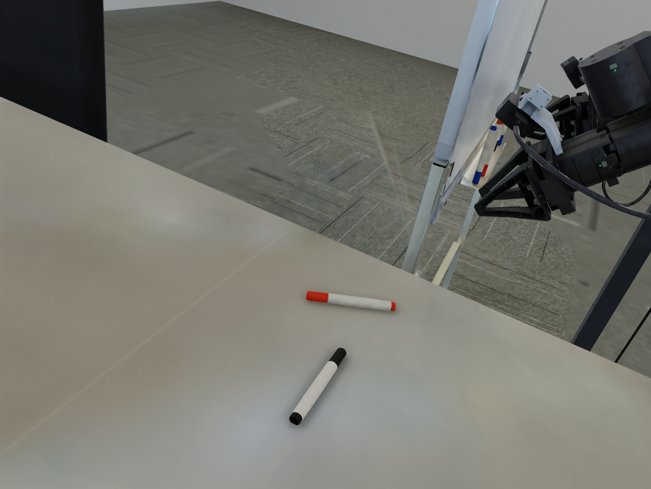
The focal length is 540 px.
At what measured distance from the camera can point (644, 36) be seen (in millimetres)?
516

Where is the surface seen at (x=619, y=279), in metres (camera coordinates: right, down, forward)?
(0.676, 0.081, 1.246)

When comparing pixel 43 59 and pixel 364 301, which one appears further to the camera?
pixel 43 59

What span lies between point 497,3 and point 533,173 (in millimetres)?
185

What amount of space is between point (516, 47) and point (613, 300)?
0.636m

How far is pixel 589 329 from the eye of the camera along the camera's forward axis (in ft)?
4.352

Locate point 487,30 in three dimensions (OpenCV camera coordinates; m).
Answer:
(0.177, -0.233, 0.591)

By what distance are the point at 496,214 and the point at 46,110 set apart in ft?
2.950

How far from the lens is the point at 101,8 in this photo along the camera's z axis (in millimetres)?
949

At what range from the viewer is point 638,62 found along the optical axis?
51.8 centimetres

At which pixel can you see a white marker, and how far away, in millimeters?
(336, 297), 587 millimeters

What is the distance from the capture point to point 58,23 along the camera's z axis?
962mm

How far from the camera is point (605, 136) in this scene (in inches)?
22.03

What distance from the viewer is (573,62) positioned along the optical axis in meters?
0.850

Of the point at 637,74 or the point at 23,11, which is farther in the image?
the point at 23,11

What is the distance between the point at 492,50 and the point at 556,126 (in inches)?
6.88

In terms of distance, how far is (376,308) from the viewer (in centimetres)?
59.5

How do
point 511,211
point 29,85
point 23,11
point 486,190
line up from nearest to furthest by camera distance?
point 511,211 < point 486,190 < point 23,11 < point 29,85
